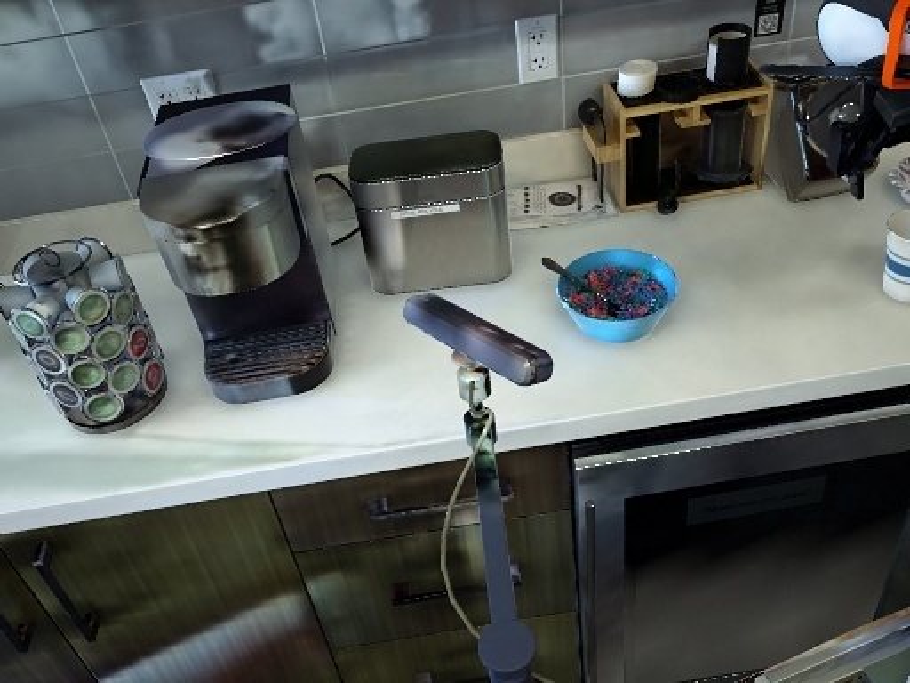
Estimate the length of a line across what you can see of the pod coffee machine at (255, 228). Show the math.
True size ~ 46.5 cm
Edges: (204, 98), (318, 385)
Apparent size = sqrt((318 - 204)**2 + (385 - 98)**2) = 309 px
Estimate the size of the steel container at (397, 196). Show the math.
True size ~ 23.4 cm
Edges: (358, 222), (508, 203)
Apparent size = sqrt((508 - 358)**2 + (222 - 203)**2) = 151 px
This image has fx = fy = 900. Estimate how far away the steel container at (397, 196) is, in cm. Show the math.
Depth = focal length * true size / apparent size = 900 * 23.4 / 151 = 139.5 cm
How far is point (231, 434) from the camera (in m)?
1.279
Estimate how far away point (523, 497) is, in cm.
133.3
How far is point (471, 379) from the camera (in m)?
0.854
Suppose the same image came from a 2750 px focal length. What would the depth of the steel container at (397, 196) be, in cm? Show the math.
Depth = focal length * true size / apparent size = 2750 * 23.4 / 151 = 426.2 cm
